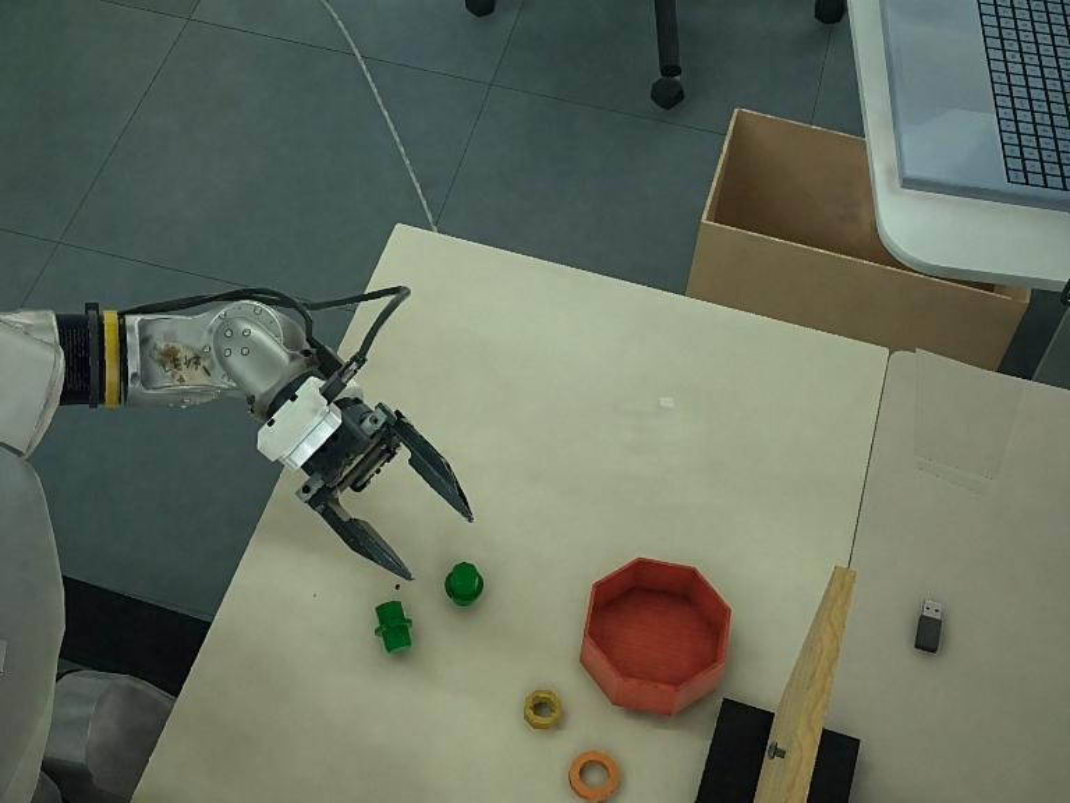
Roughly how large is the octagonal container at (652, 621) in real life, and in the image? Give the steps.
Actual size ≈ 10.0 cm
Edges: (642, 710), (670, 561)
Size in pixels = √((670 − 642)² + (710 − 561)²) = 152 px
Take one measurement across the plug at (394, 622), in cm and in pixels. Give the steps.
Actual size ≈ 3.4 cm
Edges: (394, 601), (394, 653)
Size in pixels = 653 − 601 = 52 px
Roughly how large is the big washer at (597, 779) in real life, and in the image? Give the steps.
Actual size ≈ 3.2 cm
Edges: (575, 757), (611, 793)
Size in pixels = √((611 − 575)² + (793 − 757)²) = 51 px
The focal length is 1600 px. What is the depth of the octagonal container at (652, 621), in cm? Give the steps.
Depth = focal length × actual size ÷ size in pixels = 1600 × 10.0 ÷ 152 = 105.3 cm
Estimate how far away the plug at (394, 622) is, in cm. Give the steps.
Depth = focal length × actual size ÷ size in pixels = 1600 × 3.4 ÷ 52 = 104.6 cm
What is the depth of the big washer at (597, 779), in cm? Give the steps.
Depth = focal length × actual size ÷ size in pixels = 1600 × 3.2 ÷ 51 = 100.4 cm
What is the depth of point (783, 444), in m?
1.174
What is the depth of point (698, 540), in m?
1.120
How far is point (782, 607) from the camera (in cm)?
109.2
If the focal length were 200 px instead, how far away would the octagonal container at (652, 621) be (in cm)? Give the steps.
Depth = focal length × actual size ÷ size in pixels = 200 × 10.0 ÷ 152 = 13.2 cm
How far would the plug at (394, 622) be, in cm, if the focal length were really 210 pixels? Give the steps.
Depth = focal length × actual size ÷ size in pixels = 210 × 3.4 ÷ 52 = 13.7 cm
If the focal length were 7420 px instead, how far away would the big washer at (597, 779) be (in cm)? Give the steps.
Depth = focal length × actual size ÷ size in pixels = 7420 × 3.2 ÷ 51 = 465.6 cm
